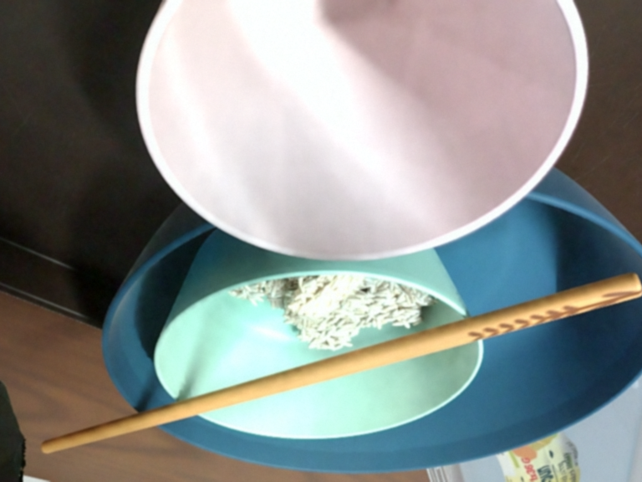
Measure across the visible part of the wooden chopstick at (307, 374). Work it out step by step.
Actual span ≈ 23.3 cm
Opposite edges: (41, 449), (640, 282)
Apparent span = √((640 − 41)² + (449 − 282)²) = 622 px
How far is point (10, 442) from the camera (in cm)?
8.8
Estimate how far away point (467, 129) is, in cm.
14.6
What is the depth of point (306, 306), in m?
0.238
